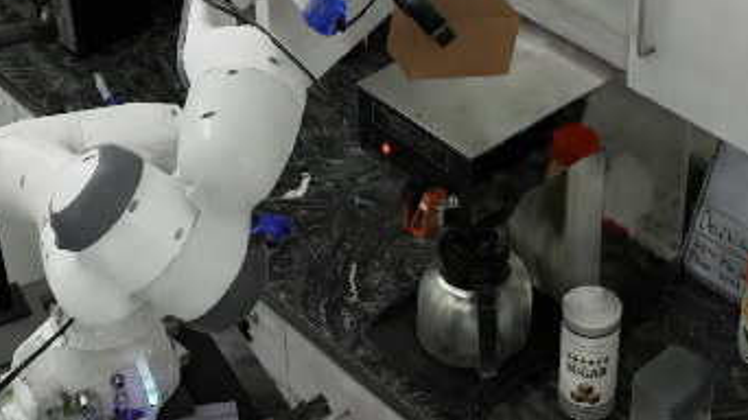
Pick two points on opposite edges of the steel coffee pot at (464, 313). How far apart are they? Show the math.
Real size ≈ 15.7 cm
Opposite edges: (417, 302), (530, 302)
Apparent size = 530 − 417 = 113 px
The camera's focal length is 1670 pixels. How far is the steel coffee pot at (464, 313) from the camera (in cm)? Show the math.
Distance from the camera = focal length × real size ÷ apparent size = 1670 × 15.7 ÷ 113 = 232.0 cm
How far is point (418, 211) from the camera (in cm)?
208.5
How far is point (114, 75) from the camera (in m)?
3.01
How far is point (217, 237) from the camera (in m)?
1.52
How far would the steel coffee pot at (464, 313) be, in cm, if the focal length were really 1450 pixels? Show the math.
Distance from the camera = focal length × real size ÷ apparent size = 1450 × 15.7 ÷ 113 = 201.5 cm
